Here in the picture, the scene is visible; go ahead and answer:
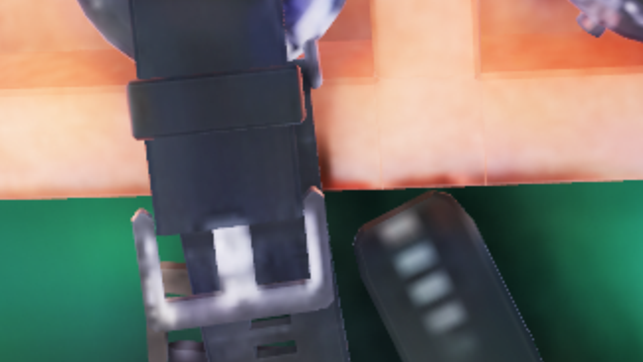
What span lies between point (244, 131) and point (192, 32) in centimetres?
1.6

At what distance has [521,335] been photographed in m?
0.24

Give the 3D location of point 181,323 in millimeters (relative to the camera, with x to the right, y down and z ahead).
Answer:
(-20, 21, 217)

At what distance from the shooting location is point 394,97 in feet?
0.73

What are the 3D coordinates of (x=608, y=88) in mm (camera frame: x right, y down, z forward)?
(43, -14, 218)

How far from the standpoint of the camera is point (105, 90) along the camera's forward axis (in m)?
0.23

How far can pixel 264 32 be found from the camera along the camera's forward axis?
207 millimetres

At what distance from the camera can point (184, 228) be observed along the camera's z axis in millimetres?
211

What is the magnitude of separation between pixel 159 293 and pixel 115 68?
0.04 metres

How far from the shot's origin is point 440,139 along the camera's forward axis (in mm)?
225

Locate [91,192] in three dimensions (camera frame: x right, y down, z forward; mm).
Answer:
(-36, 2, 234)

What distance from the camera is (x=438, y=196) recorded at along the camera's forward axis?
0.23 m

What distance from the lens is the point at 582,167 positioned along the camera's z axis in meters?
0.23

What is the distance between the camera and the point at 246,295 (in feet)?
0.71
